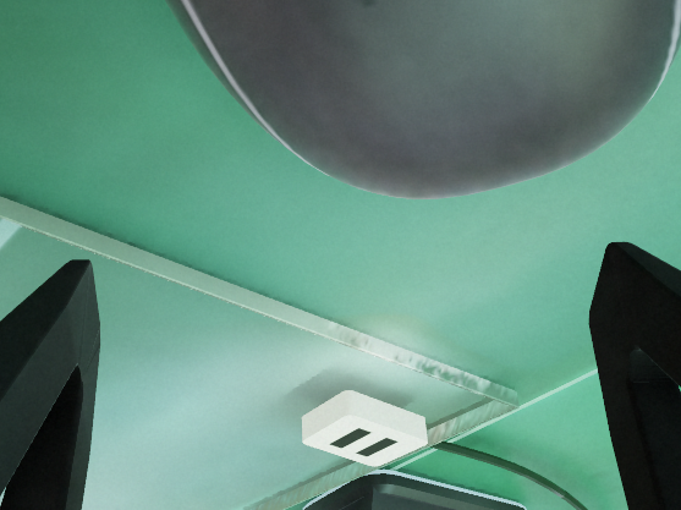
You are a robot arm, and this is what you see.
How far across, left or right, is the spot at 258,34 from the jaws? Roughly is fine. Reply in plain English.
The side offset from the fingertips to the spot at 258,34 works out to 0.01 m left.

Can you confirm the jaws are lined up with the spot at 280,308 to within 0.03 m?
nope

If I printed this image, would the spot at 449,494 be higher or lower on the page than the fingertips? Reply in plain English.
The spot at 449,494 is lower in the image.

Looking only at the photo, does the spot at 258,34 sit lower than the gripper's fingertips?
Nope.

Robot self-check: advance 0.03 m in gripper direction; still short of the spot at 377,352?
yep

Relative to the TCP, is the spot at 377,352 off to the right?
yep

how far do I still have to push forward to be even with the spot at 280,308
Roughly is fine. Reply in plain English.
The remaining forward travel before the fingers are even with the spot at 280,308 is 0.07 m.

